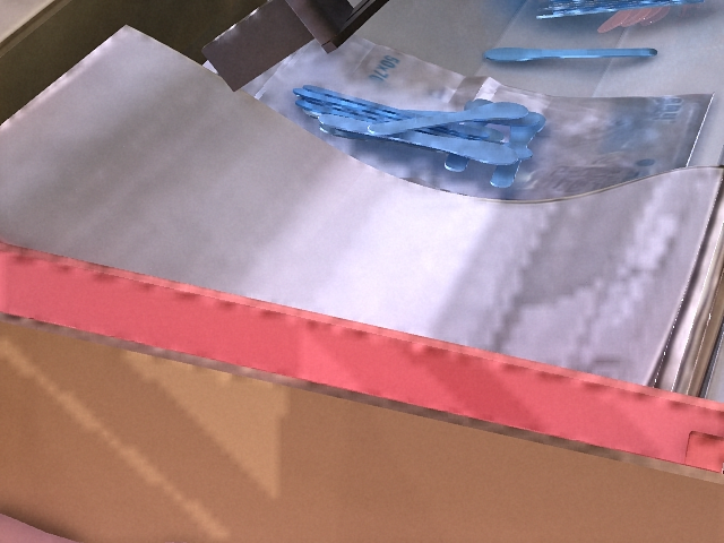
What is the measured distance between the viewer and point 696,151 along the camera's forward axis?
115.5cm

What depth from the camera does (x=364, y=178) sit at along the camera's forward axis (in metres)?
1.106

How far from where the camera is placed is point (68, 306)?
88.6cm

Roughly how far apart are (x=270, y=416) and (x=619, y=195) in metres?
0.445

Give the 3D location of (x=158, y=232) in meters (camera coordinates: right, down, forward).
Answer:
(-0.103, -0.020, 0.971)

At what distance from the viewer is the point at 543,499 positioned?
25.38 inches

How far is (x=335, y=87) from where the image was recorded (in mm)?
1209

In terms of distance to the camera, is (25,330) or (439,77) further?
(439,77)

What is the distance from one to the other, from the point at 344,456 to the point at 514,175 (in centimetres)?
49.4

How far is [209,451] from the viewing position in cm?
67.8

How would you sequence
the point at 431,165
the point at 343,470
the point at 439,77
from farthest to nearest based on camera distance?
the point at 439,77, the point at 431,165, the point at 343,470

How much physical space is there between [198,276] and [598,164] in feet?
0.992

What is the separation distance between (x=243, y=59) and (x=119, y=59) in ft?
0.917

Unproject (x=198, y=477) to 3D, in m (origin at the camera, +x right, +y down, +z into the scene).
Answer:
(-0.059, 0.074, 0.685)

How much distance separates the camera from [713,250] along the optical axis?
966 mm

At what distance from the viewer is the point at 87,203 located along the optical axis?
960 millimetres

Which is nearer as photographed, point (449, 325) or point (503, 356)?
point (503, 356)

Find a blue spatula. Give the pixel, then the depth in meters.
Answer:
(485,151), 1.132 meters
